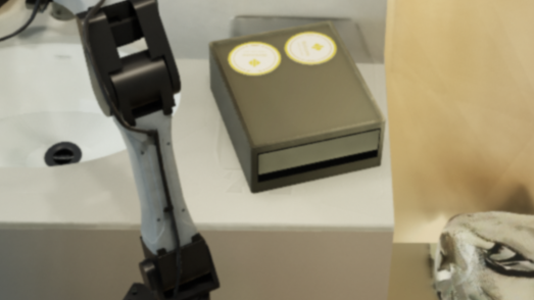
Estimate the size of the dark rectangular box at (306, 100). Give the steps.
Real span ≈ 22.5 cm
Endpoints: (222, 119), (368, 87)
Span in the image = √((368 − 222)² + (119 − 87)²) = 149 px
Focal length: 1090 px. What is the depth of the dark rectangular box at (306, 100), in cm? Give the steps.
Distance = focal length × real span ÷ span in the image = 1090 × 22.5 ÷ 149 = 164.6 cm
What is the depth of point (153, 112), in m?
1.304
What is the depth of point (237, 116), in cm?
156.0
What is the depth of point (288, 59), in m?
1.658
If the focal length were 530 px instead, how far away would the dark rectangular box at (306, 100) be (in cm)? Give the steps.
Distance = focal length × real span ÷ span in the image = 530 × 22.5 ÷ 149 = 80.0 cm
